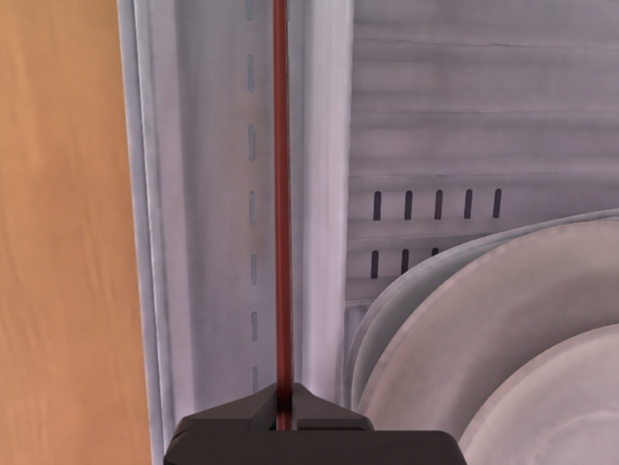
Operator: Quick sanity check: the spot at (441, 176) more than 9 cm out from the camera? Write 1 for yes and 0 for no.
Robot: 1
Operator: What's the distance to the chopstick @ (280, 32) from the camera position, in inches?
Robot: about 5.9 in
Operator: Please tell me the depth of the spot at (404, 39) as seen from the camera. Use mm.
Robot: about 188 mm
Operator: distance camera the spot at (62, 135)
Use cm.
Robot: about 21.1 cm
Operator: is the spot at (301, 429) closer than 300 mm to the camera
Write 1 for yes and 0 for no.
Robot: 1
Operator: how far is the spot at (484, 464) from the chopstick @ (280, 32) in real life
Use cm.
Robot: about 18.0 cm
